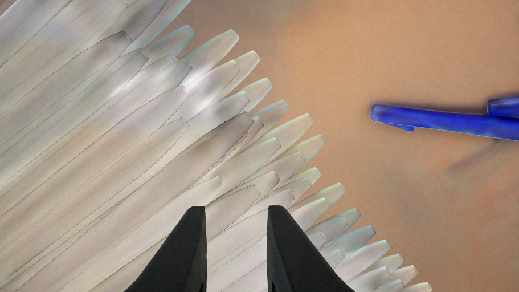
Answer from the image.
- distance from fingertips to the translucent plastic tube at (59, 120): 6.2 cm
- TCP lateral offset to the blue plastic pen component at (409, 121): Right by 5.4 cm
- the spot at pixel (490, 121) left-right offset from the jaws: Right by 7.9 cm
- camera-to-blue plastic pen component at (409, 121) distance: 17.8 cm
